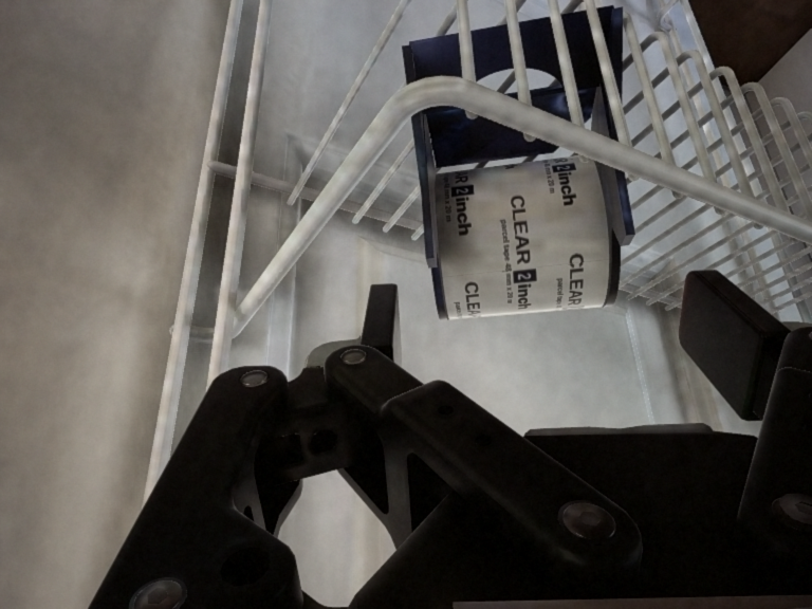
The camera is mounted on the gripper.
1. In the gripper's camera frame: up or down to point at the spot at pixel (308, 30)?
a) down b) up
b
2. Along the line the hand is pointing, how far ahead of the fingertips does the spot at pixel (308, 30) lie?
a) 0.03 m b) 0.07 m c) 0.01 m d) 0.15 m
d
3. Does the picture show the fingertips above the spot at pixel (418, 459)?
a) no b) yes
b
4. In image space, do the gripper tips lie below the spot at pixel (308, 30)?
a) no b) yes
b
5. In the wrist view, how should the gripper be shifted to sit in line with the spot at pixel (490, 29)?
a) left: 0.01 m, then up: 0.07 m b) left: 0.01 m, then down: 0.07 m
a
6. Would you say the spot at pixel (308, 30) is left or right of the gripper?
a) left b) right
a
